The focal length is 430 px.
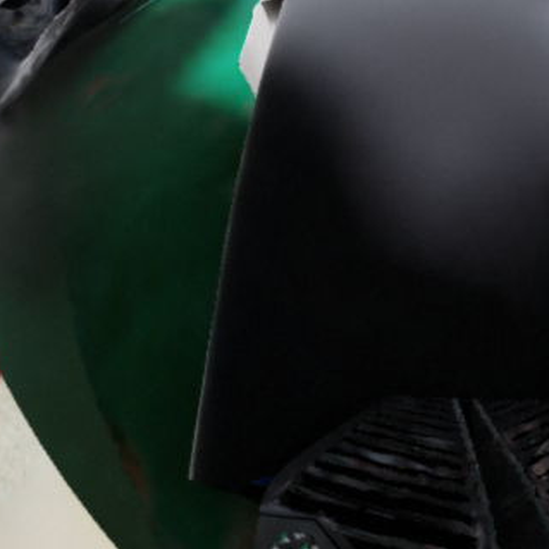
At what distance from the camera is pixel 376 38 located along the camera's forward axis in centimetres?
12.0

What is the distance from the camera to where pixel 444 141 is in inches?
3.63

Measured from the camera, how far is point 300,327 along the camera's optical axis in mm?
86

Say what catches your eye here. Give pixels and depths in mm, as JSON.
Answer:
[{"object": "crumpled black bag", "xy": [23, 45], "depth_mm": 388}]

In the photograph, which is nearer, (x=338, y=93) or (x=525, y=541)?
(x=525, y=541)

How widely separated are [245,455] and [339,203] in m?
0.058

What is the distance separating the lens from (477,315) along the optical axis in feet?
0.237

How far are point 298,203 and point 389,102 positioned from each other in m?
0.038

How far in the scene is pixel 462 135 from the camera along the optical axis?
9.1cm

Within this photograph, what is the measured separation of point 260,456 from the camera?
80 millimetres

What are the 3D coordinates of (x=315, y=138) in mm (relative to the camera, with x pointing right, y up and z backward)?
(10, 35, -108)

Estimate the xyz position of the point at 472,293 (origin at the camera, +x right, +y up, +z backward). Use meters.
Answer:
(0.037, -0.003, -0.074)

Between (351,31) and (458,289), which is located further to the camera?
(351,31)

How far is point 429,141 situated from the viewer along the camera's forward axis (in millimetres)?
94

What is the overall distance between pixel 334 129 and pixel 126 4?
0.343 meters

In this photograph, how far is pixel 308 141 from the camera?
0.355ft

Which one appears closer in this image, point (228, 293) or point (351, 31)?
point (228, 293)

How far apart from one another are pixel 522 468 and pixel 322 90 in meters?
0.108
